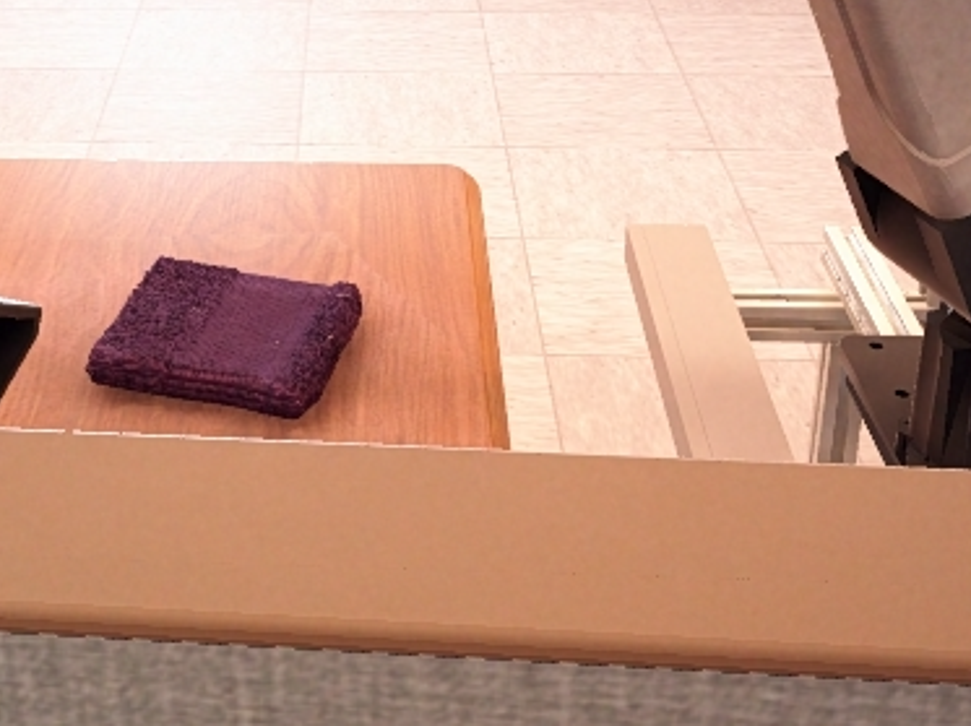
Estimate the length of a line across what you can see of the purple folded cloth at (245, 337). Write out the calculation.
Real size ~ 10.2 cm
Edge pixels: (120, 314), (337, 354)
Apparent size = sqrt((337 - 120)**2 + (354 - 314)**2) = 221 px
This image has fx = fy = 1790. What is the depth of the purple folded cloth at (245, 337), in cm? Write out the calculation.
Distance from the camera = focal length * real size / apparent size = 1790 * 10.2 / 221 = 82.6 cm
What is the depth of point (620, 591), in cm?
30.1
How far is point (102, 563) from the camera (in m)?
0.310
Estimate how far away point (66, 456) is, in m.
0.341
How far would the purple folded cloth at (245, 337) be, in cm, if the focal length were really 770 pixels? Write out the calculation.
Distance from the camera = focal length * real size / apparent size = 770 * 10.2 / 221 = 35.5 cm
